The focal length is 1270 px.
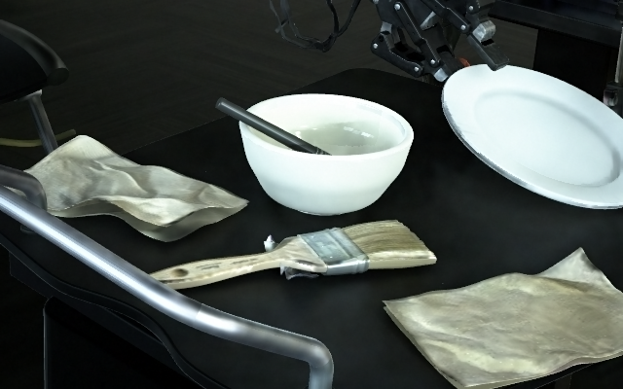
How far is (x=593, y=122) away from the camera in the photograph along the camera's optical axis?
3.679 ft

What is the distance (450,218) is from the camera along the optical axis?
0.988 metres

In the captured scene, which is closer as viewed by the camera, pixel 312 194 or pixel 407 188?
pixel 312 194

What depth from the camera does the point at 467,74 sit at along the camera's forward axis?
110.4 cm

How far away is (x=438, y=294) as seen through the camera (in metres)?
0.863

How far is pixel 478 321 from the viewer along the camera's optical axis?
834 millimetres

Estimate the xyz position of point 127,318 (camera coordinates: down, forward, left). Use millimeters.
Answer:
(82, 840, 122)

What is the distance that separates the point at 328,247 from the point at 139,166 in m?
0.206

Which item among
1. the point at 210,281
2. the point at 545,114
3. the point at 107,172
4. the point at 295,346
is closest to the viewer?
the point at 295,346

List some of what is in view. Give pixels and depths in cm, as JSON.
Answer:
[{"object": "dark grey pen", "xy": [250, 120], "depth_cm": 95.4}, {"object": "paint brush", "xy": [346, 242], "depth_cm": 90.5}, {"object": "crumpled beige cloth", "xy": [148, 197], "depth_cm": 96.9}, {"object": "white plate", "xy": [534, 143], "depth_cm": 106.9}]

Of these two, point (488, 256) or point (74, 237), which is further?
point (488, 256)

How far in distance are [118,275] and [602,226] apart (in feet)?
1.475

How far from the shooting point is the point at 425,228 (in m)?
0.969

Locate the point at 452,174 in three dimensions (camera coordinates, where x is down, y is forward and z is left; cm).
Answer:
(-1.7, 106.5, -11.8)

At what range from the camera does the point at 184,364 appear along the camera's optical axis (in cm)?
77.9

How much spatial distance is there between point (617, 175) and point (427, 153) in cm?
16.2

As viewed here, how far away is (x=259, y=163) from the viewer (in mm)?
943

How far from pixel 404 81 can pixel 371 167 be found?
0.361 meters
